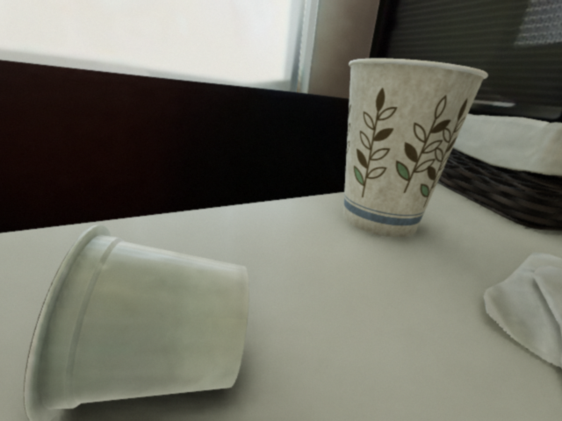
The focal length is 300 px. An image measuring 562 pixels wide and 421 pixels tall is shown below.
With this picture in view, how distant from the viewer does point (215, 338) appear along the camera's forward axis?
7.8cm

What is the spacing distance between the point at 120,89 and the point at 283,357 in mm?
682

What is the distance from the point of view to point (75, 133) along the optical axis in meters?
0.606

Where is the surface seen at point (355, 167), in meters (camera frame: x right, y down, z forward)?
(0.054, -0.030, 0.210)

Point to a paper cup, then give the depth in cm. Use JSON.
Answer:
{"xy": [420, 97], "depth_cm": 16.7}

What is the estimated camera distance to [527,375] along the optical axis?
0.109m

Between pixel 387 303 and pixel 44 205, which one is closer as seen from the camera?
pixel 387 303

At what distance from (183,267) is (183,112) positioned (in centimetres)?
68.1

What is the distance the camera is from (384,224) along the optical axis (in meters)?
0.209

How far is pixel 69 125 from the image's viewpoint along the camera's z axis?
599mm

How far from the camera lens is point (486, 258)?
0.196 meters

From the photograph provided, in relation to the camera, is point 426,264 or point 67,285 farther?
point 426,264

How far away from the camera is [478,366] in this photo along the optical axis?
4.39 inches

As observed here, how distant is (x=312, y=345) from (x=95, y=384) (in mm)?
72

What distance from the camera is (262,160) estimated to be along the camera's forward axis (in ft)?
2.676

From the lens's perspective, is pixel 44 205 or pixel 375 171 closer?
pixel 375 171

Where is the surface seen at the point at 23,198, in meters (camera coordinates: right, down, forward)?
(-0.488, -0.023, 0.591)

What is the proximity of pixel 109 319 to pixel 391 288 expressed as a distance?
131mm
